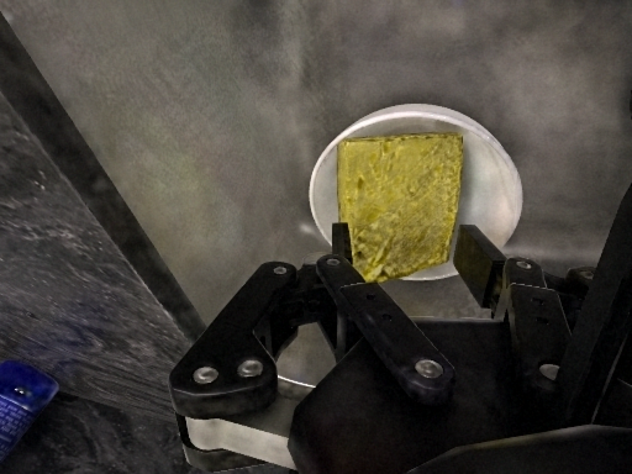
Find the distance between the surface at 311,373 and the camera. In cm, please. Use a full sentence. The camera sees the surface at 311,373 at a depth of 22.2 cm.
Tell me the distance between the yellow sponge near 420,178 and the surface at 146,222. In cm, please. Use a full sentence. The estimated distance from the surface at 146,222 to the yellow sponge near 420,178 is 14.5 cm.
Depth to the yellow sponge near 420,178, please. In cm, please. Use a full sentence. Measured from the camera, the yellow sponge near 420,178 is 20.1 cm away.
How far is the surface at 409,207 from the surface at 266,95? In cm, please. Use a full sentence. Measured point to point, the surface at 409,207 and the surface at 266,95 are 11.3 cm apart.
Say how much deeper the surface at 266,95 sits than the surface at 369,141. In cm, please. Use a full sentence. Subtracting the depth of the surface at 369,141 from that of the surface at 266,95 gives 3.8 cm.
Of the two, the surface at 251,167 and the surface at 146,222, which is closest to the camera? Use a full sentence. Of the two, the surface at 251,167 and the surface at 146,222, the one nearest the camera is the surface at 146,222.
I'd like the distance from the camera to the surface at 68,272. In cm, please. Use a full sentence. The surface at 68,272 is at a depth of 16.8 cm.
